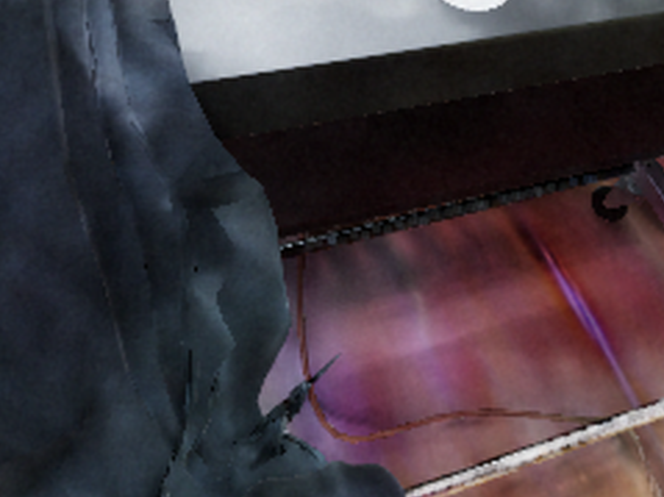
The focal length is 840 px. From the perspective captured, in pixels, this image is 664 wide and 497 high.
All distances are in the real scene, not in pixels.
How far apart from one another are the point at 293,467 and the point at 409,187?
26.2 cm

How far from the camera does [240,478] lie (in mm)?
755

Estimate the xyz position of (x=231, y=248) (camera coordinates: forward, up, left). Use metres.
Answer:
(0.626, 0.000, 0.066)

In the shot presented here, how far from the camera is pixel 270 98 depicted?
1.771 ft

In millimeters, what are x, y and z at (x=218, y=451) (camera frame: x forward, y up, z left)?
(769, -174, 91)

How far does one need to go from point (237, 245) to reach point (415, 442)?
0.34 meters

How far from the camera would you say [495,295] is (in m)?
0.96

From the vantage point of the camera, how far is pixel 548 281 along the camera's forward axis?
96.7 cm

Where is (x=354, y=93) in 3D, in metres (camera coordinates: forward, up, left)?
(0.551, 0.101, -0.017)

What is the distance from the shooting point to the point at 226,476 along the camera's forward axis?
760 mm

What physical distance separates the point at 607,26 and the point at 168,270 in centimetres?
34.7

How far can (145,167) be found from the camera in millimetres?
545

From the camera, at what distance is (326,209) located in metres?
0.76

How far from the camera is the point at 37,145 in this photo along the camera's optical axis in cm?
47.2

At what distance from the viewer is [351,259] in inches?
39.53
